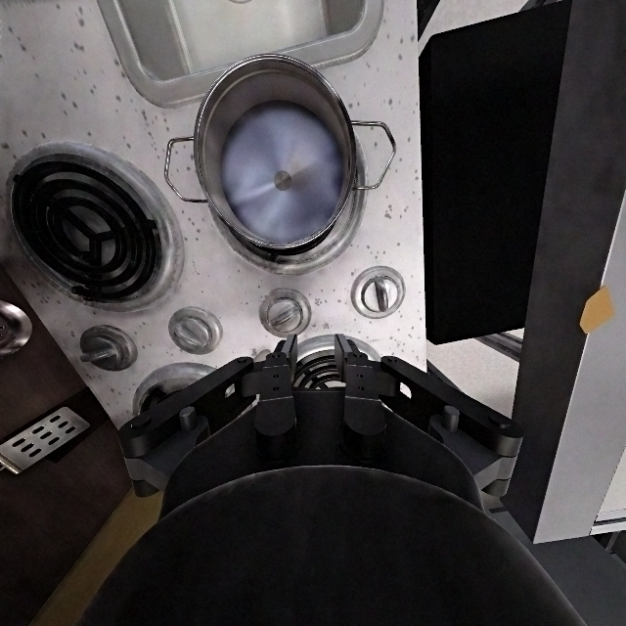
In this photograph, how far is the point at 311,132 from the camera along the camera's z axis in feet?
0.428

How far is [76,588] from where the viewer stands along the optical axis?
6.56 inches

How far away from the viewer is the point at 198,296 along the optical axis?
189mm

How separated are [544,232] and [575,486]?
241 mm

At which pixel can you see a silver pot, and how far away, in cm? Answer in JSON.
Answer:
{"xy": [289, 148], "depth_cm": 13.5}

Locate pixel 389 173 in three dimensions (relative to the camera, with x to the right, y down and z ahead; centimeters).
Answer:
(6.4, -11.7, 16.0)

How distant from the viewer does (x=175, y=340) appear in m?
0.196

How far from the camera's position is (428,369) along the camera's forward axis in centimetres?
45.6

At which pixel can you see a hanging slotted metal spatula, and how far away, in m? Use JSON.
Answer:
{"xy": [16, 456], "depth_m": 0.155}

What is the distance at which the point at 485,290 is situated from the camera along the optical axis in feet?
1.106

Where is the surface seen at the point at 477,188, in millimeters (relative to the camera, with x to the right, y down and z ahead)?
(248, -188, 288)

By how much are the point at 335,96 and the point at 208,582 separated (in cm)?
16.9

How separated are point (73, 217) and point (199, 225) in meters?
0.095

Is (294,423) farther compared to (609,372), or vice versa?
(609,372)

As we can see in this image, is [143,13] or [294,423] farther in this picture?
[143,13]

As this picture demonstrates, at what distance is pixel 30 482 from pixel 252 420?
0.882 ft

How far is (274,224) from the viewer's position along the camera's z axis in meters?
0.148

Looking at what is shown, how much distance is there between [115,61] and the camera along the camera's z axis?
13.5 centimetres

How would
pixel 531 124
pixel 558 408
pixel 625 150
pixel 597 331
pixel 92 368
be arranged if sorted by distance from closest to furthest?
1. pixel 625 150
2. pixel 597 331
3. pixel 558 408
4. pixel 92 368
5. pixel 531 124

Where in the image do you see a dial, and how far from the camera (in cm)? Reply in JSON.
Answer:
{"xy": [380, 293], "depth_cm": 17.1}
